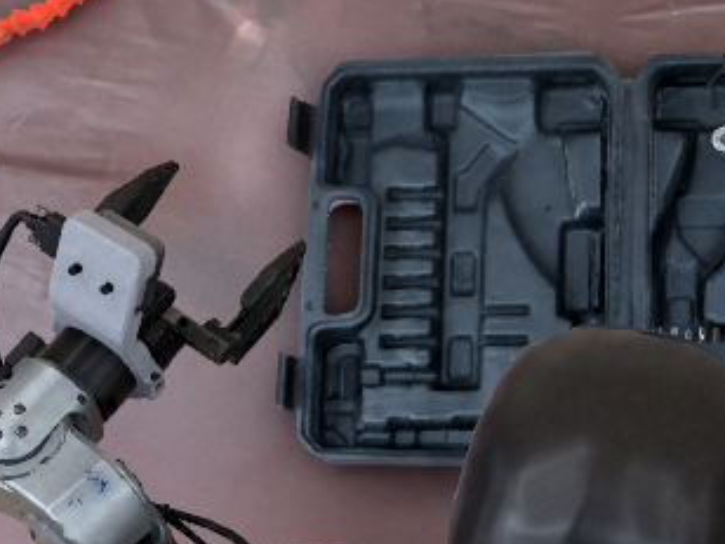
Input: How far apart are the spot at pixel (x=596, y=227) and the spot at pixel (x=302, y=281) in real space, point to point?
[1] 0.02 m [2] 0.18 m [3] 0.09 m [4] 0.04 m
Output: 2
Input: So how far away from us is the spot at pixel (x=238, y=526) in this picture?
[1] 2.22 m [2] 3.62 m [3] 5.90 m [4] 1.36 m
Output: 4
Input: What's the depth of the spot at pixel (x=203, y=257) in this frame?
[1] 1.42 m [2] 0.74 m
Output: 1
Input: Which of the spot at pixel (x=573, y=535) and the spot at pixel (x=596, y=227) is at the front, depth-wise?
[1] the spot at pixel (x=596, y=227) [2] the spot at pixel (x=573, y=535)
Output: 2
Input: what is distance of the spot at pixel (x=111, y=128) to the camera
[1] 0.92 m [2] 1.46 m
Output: 2
